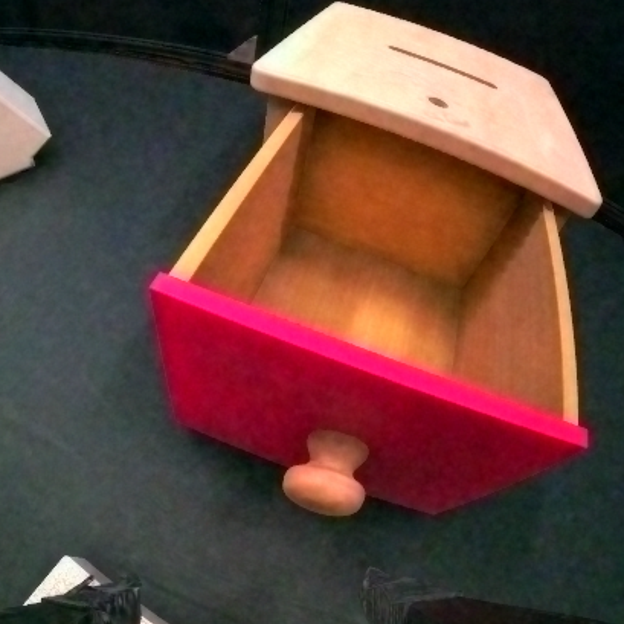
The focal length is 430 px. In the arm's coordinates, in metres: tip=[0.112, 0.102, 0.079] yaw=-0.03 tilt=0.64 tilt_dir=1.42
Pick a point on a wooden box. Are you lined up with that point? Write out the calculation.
Wooden box: pixel (345, 234)
Going straight down, the gripper lands at: (239, 583)
Offset right in the image ≈ 0.051 m
Offset up in the image ≈ 0.165 m
Image right, in the arm's axes = (cos(yaw), sin(yaw)) = (cos(-0.03), sin(-0.03)) = (1.000, -0.030)
Image up, in the arm's axes = (-sin(yaw), cos(yaw)) = (0.030, 1.000)
Move = offset right · image right + offset up · image up = 0.051 · (1.000, -0.030) + 0.165 · (0.030, 1.000) = (0.056, 0.163) m
Goal = tip + move = (0.112, 0.102) + (0.056, 0.163) = (0.168, 0.265) m
Distance to move = √(0.056² + 0.163²) = 0.172 m
Lined up (within 0.02 m)? 0.172 ≥ 0.02, so no
